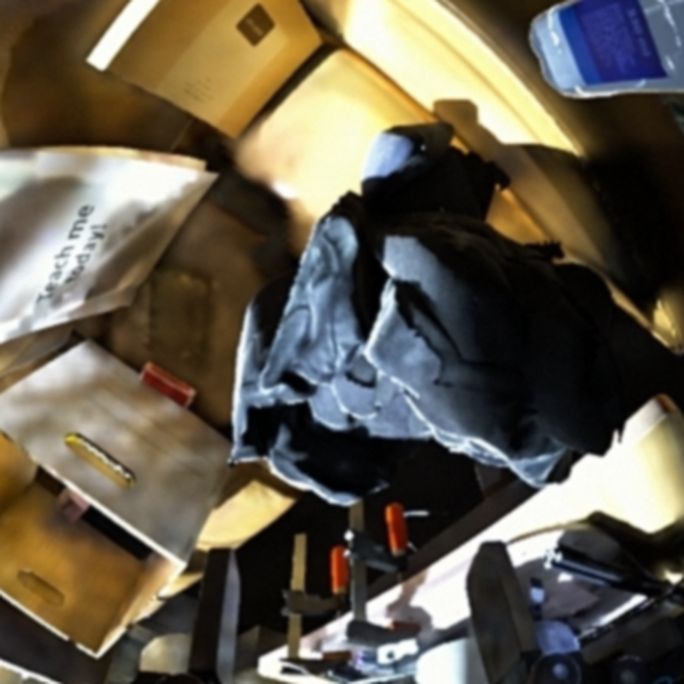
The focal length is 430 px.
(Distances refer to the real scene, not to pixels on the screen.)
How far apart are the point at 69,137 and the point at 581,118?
38.1 cm

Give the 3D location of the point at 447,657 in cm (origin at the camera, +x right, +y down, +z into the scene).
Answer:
(12.7, 33.9, 36.7)

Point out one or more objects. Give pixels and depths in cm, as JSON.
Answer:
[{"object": "brown package", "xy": [231, 28], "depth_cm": 30.4}, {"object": "dark crumpled garment", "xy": [389, 356], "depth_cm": 23.0}, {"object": "white rectangular sheet", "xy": [89, 257], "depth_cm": 39.4}, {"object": "open box", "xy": [23, 430], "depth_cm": 38.2}, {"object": "water bottle", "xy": [603, 65], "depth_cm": 15.5}]

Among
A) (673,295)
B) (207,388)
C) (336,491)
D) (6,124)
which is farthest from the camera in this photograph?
(207,388)

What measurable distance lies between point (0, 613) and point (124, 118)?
60.65 inches

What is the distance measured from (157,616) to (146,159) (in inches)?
75.17

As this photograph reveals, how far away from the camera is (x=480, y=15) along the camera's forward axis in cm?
20.8

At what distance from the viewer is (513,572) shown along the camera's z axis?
0.092m

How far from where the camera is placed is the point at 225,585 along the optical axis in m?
0.085

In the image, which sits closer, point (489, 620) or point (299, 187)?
point (489, 620)

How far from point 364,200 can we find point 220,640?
392mm

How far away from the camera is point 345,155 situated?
466mm

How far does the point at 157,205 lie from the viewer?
42.5 centimetres

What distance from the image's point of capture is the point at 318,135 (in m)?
0.460

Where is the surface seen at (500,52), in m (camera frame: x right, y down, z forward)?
(0.102, -0.191, 0.221)

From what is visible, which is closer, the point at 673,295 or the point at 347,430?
the point at 673,295

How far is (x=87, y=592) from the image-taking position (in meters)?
0.583

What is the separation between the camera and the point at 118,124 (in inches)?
12.69
